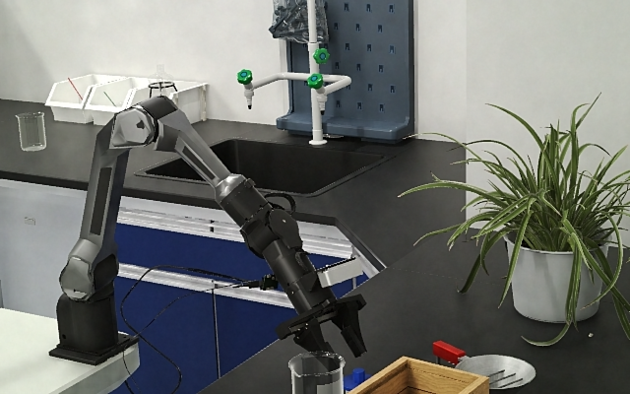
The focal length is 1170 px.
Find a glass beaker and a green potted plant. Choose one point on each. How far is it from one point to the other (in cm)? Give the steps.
Glass beaker: pixel (28, 143), depth ≈ 325.7 cm
Green potted plant: pixel (537, 246), depth ≈ 195.9 cm
Offset across the image ≈ 119.3 cm
Depth offset = 325.7 − 195.9 = 129.8 cm
Distance = √(offset across the image² + depth offset²) = √(119.3² + 129.8²) = 176.3 cm
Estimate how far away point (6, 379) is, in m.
1.823
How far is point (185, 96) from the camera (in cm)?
349.4
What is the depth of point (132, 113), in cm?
173.1
